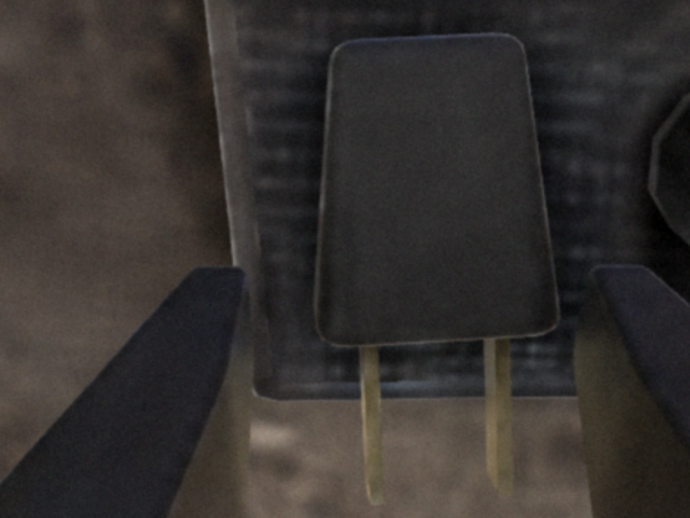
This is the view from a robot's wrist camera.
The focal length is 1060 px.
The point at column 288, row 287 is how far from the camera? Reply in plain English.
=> The point at column 288, row 287 sits 0.105 m from the camera.
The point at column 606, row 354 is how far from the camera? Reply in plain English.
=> The point at column 606, row 354 sits 0.075 m from the camera.
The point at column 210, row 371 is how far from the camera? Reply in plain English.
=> The point at column 210, row 371 sits 0.067 m from the camera.
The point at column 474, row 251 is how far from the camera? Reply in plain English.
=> The point at column 474, row 251 sits 0.090 m from the camera.
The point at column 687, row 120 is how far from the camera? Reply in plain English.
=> The point at column 687, row 120 sits 0.097 m from the camera.
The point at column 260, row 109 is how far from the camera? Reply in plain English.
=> The point at column 260, row 109 sits 0.100 m from the camera.
